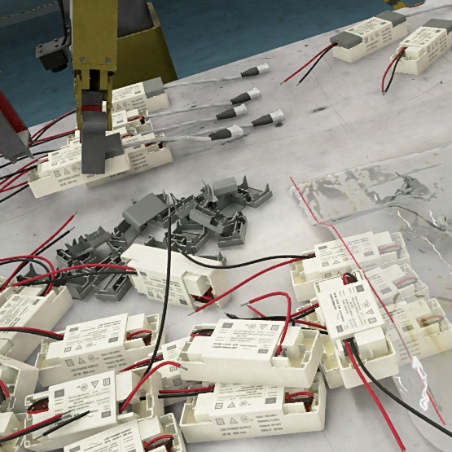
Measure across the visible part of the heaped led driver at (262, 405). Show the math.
True span ≈ 10.8 cm
Endpoints: (182, 413), (325, 400)
Span in the image = √((325 − 182)² + (413 − 400)²) = 144 px
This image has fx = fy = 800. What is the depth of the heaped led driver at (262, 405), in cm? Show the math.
Depth = focal length × true span / span in the image = 800 × 10.8 / 144 = 60.0 cm
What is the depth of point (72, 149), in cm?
86.5
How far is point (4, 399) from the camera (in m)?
0.604
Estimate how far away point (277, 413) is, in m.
0.567
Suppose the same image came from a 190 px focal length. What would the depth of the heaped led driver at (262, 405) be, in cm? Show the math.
Depth = focal length × true span / span in the image = 190 × 10.8 / 144 = 14.2 cm
